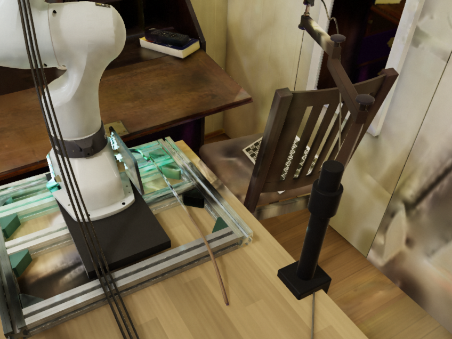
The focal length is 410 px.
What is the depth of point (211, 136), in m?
2.52
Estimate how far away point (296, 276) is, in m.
0.81
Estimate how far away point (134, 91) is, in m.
1.32
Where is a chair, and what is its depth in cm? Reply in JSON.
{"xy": [255, 182], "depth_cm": 126.2}
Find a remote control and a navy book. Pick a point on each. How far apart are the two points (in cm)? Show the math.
Remote control: pixel (179, 39), depth ≈ 143.7 cm
Navy book: pixel (163, 47), depth ≈ 146.9 cm
Difference across the image ≈ 6.0 cm
Depth difference = 146.9 - 143.7 = 3.2 cm
Distance = √(difference across the image² + depth difference²) = √(6.0² + 3.2²) = 6.8 cm
